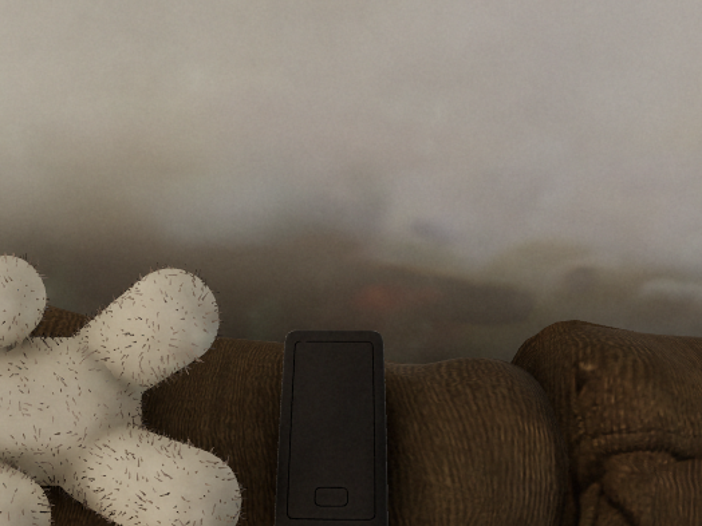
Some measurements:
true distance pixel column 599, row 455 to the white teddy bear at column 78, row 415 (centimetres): 22.1
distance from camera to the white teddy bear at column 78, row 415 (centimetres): 16.2
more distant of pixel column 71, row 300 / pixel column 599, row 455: pixel column 71, row 300
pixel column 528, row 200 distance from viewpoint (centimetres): 34.2
